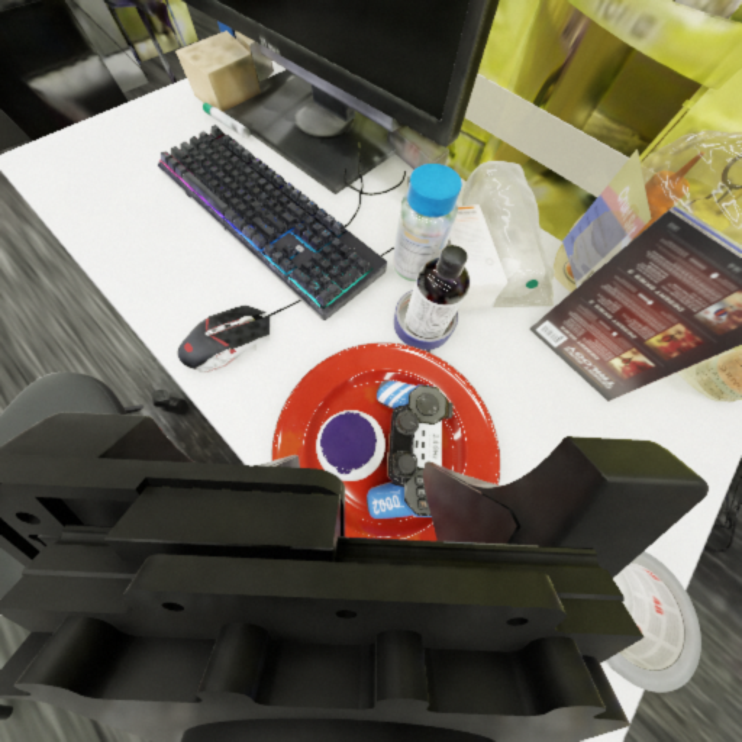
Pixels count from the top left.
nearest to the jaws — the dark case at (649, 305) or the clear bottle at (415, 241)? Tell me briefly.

the clear bottle

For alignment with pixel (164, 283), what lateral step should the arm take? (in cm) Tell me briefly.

Just about 30.9cm left.

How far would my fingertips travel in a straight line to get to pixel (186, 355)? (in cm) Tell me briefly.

29.0cm away.

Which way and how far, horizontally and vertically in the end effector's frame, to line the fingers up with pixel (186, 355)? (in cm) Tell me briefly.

Move the gripper 22.6cm left and 2.5cm down.

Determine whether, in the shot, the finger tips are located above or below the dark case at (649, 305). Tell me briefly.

The finger tips appear below the dark case at (649, 305) in the shot.

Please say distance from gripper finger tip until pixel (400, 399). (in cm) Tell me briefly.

Approximately 16.3cm.

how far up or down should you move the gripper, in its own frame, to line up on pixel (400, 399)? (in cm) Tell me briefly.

Move 6.2cm down.

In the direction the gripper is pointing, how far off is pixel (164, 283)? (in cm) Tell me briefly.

It's 29.7cm.

